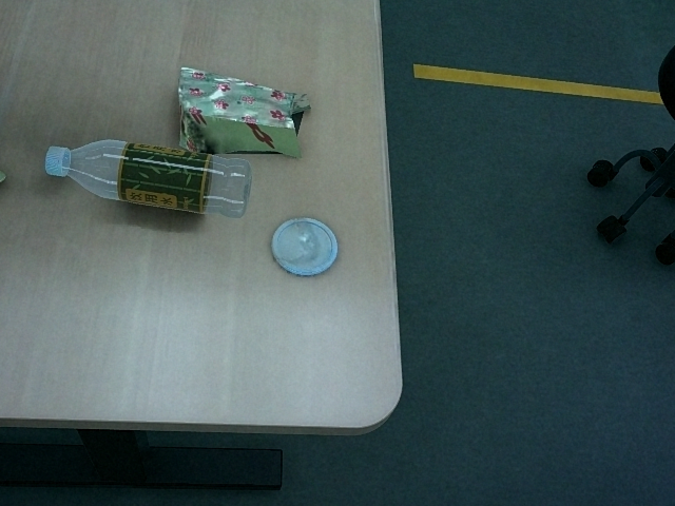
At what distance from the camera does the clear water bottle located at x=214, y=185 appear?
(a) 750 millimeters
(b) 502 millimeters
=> a
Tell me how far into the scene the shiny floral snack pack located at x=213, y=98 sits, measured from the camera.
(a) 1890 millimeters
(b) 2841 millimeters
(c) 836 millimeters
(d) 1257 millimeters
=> c
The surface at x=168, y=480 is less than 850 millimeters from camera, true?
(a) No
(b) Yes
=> a
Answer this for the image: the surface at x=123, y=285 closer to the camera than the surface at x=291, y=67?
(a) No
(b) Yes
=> b
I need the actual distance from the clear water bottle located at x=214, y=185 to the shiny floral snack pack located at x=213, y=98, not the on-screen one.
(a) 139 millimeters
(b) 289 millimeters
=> a
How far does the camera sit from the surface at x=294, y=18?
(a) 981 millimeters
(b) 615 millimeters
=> a
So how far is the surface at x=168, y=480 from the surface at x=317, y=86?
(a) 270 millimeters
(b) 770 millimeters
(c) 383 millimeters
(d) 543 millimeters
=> b
